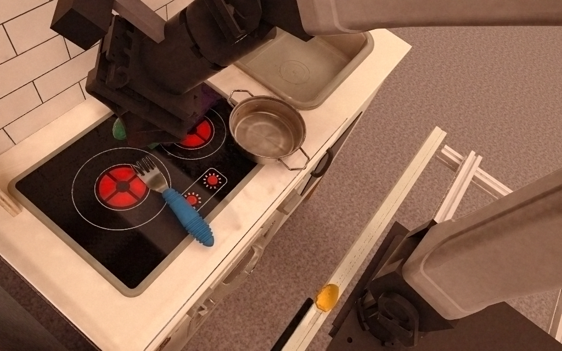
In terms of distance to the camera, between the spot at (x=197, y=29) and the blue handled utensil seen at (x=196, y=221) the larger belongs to the blue handled utensil seen at (x=196, y=221).
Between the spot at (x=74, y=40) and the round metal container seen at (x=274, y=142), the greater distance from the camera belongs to the round metal container seen at (x=274, y=142).
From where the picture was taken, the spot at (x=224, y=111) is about 20.9 in away.
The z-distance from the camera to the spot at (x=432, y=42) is 69.5 in.
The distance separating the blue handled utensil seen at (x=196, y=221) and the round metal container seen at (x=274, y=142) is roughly 6.2 in.
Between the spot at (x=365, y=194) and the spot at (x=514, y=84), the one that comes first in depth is the spot at (x=365, y=194).
